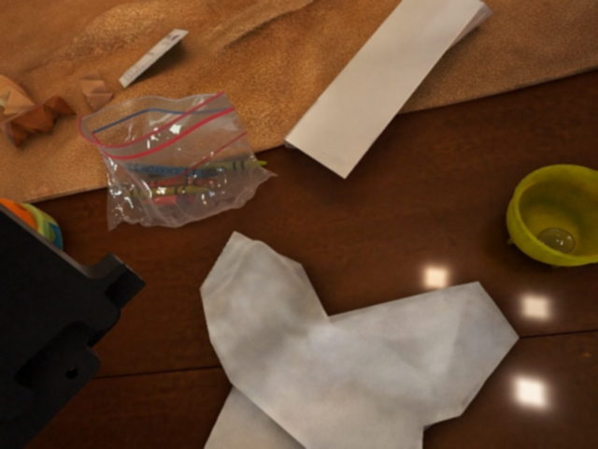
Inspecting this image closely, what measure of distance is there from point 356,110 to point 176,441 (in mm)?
247

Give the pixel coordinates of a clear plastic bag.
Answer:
(179, 139)

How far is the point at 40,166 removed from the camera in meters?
0.32

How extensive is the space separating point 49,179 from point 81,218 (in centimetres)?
5.8

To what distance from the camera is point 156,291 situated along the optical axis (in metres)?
0.25

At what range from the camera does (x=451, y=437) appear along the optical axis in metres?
0.18

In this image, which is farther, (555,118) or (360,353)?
(555,118)

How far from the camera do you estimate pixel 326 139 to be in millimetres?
229

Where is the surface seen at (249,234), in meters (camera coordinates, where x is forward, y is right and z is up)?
(0.256, -0.038, -0.008)

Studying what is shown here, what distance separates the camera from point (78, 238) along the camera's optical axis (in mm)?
286

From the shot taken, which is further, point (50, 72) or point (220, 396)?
point (50, 72)

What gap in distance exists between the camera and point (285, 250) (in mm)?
245

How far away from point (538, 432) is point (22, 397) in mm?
227

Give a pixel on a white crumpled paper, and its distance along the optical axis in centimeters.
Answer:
[379, 403], 18.5 centimeters

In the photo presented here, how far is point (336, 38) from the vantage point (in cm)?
29.9

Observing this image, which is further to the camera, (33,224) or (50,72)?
(50,72)

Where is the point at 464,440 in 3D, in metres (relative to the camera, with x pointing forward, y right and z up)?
(0.181, 0.091, -0.118)

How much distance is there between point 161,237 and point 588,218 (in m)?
0.30

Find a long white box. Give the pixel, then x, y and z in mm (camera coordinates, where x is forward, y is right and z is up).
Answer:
(426,23), at (242, 93, 147)

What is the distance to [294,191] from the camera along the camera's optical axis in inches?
10.36
